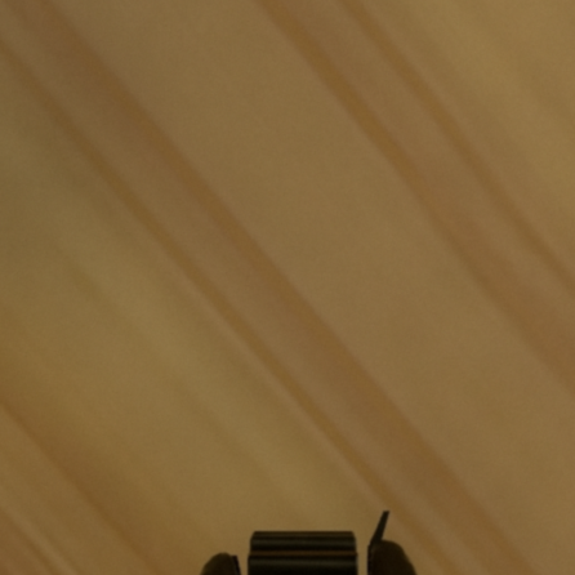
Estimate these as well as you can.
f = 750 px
For this image, determine the depth of the spot at 94,236. Round it. Tell me briefly.
Answer: The depth at the spot at 94,236 is 15 centimetres.
Let me know the depth of the spot at 249,317. Round it. Use a full sentence.
Answer: The distance from the camera to the spot at 249,317 is 15 centimetres.
is the spot at 478,252 closer than 8 centimetres to the camera
Answer: no
Looking at this photo, what's the depth of the spot at 293,89? Round it. Tell me briefly.
Answer: The depth of the spot at 293,89 is 14 centimetres.
how far away is the spot at 240,261 from the camera in this shot
Round it. Use a full sentence.
Answer: As far as I can tell, the spot at 240,261 is 15 centimetres from the camera.
